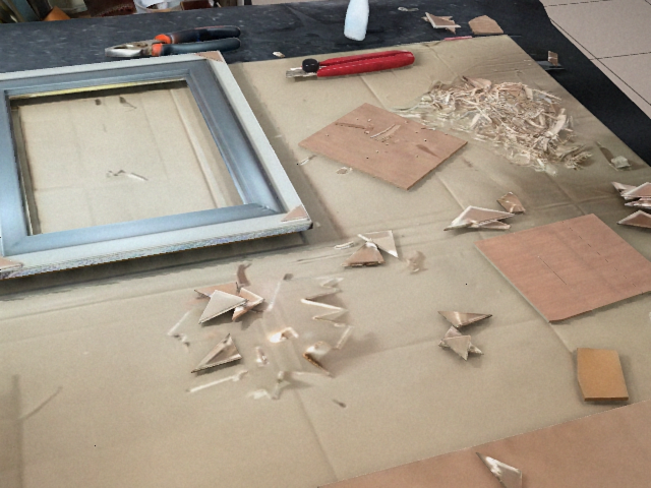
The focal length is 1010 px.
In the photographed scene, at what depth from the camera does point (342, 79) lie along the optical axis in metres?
1.23

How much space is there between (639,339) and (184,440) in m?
0.39

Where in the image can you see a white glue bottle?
(357, 26)

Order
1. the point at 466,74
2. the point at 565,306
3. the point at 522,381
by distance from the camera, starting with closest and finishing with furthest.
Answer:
the point at 522,381 < the point at 565,306 < the point at 466,74

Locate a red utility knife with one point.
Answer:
[330, 65]

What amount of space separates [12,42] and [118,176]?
36.3 cm

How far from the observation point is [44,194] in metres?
1.00

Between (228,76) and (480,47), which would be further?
(480,47)

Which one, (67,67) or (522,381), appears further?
(67,67)

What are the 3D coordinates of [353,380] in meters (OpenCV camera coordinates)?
(0.022, 0.109, 0.806)

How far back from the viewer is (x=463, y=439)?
0.76m

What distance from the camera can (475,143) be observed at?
3.653 ft

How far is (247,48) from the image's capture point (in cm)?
129.5

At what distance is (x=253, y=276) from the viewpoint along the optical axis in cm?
90.9

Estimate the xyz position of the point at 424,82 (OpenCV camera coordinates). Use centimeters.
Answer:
(12.0, -19.5, 122.7)

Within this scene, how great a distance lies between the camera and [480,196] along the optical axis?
1.03 metres

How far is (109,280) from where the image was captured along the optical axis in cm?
89.7

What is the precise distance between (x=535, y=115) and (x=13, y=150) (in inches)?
22.71

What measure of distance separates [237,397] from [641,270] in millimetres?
398
